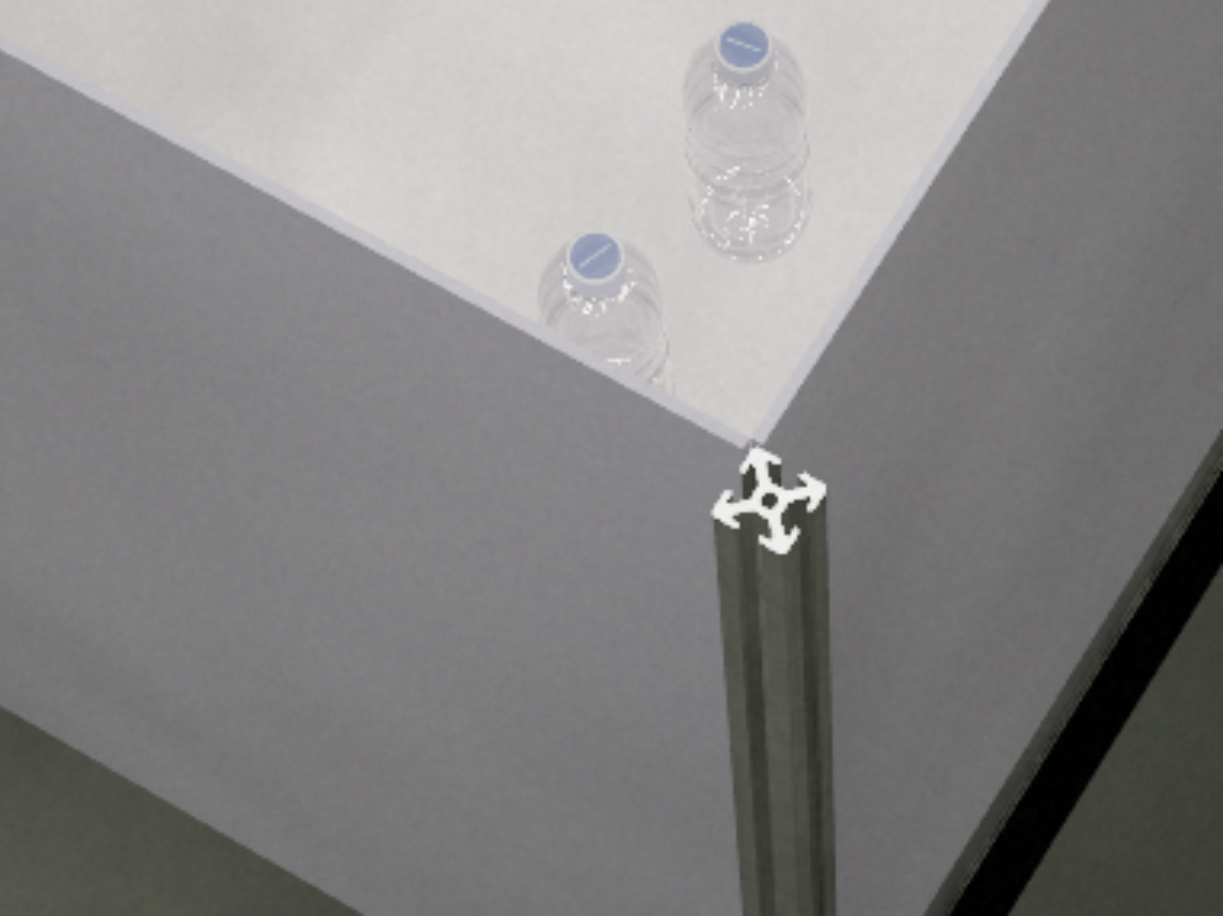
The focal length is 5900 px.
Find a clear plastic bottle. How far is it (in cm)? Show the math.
Location: (725, 145)
Endpoints: (685, 150), (809, 146)
Apparent size = √((809 - 685)² + (150 - 146)²) = 124 px
Actual size ≈ 6.3 cm
Distance = focal length × actual size / apparent size = 5900 × 6.3 / 124 = 299.8 cm
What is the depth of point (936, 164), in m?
2.128
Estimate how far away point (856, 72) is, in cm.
315.6
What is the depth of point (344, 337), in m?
2.238
